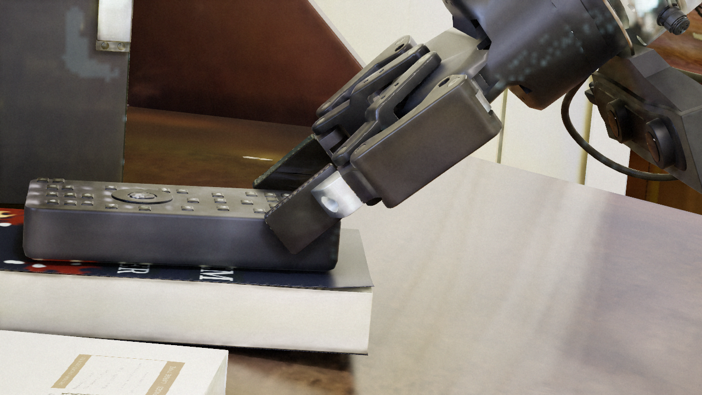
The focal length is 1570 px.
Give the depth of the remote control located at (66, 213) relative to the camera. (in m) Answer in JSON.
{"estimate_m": 0.660}
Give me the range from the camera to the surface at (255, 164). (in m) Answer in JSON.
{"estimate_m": 1.069}
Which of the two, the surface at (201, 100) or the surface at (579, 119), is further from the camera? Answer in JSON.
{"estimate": "surface at (579, 119)"}
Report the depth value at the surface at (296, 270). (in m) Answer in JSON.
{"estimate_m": 0.688}
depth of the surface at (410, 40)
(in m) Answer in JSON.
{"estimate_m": 0.749}
